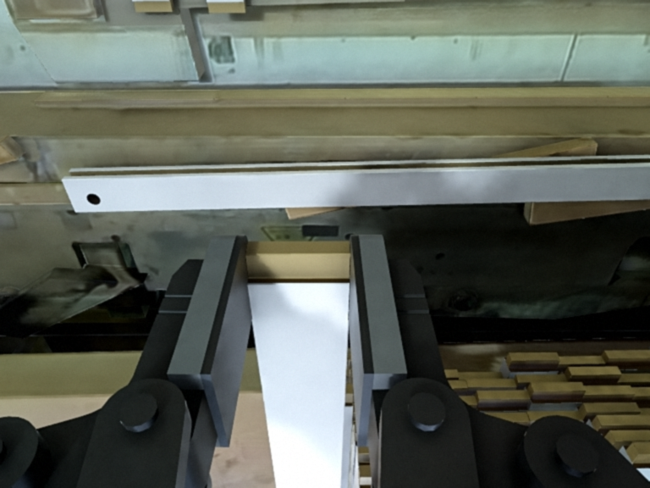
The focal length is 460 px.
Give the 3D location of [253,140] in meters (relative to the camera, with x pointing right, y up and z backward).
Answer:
(-0.043, 0.063, -0.281)

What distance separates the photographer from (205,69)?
340 mm

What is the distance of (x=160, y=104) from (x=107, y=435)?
0.29m

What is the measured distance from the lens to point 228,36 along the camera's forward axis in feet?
1.07

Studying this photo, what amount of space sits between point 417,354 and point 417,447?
20mm

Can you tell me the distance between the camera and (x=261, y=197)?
27.5 cm

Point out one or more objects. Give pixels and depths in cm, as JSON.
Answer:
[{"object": "white side rail", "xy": [552, 187], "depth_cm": 27.2}, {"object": "white slat", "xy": [314, 402], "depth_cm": 12.9}, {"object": "wood strip", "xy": [577, 145], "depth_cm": 27.5}]

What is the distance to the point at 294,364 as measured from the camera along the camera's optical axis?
0.389 feet

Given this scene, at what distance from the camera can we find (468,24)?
1.056 ft

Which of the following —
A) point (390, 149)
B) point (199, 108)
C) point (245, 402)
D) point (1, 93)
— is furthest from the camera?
point (1, 93)

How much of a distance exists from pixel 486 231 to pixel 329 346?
0.29 meters

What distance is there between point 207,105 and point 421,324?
0.28m

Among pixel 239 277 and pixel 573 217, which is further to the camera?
pixel 573 217

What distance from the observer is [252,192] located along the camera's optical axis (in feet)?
0.90

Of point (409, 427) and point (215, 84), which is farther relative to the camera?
point (215, 84)

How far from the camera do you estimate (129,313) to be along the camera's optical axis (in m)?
0.44

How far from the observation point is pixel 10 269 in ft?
1.29

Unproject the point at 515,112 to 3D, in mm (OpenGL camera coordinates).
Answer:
(126, 87, -309)
